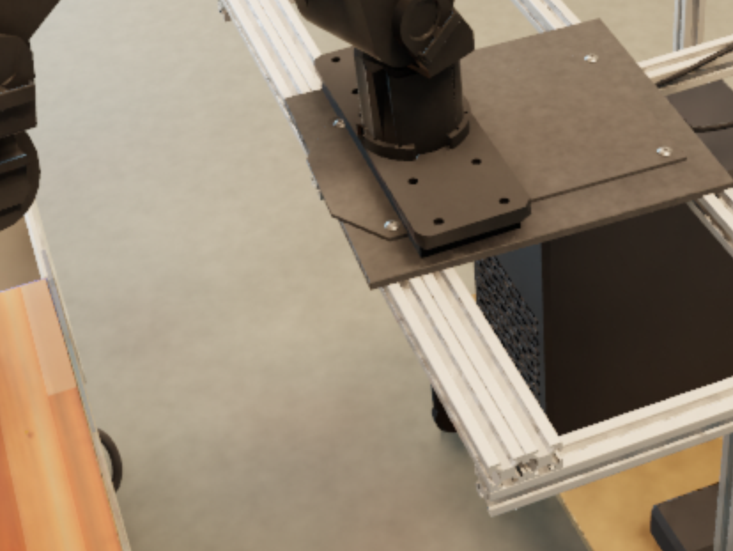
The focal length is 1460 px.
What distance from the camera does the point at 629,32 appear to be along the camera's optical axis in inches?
80.48

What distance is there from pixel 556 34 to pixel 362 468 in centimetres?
65.4

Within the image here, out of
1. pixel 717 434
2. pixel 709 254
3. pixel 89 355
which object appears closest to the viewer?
pixel 717 434

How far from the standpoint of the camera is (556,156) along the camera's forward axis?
2.906 feet

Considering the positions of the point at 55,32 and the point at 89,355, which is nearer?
the point at 89,355

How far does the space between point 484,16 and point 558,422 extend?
99.6 cm

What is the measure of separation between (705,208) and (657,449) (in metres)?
0.167

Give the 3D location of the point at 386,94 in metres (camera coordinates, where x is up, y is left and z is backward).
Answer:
(0.105, -0.012, -0.845)

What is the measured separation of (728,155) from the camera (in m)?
1.148

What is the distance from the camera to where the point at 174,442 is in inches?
61.61

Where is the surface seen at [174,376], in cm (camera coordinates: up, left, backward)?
(-11.3, 21.5, -163.6)

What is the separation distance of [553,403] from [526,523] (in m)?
0.252

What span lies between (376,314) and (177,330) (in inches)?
9.06

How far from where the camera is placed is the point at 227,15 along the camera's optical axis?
112.2cm

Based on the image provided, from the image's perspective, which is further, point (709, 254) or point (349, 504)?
point (349, 504)

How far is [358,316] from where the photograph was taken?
1.679 metres

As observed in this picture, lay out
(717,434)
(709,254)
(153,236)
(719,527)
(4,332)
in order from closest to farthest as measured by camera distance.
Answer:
(717,434), (719,527), (4,332), (709,254), (153,236)

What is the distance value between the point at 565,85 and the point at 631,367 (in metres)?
0.372

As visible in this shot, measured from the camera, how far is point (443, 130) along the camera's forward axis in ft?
2.824

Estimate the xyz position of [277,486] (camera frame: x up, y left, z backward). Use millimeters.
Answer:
(-215, 92, -1508)

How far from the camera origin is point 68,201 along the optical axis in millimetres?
1887

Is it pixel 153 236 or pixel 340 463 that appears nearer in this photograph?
pixel 340 463

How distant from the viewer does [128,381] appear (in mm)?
1637
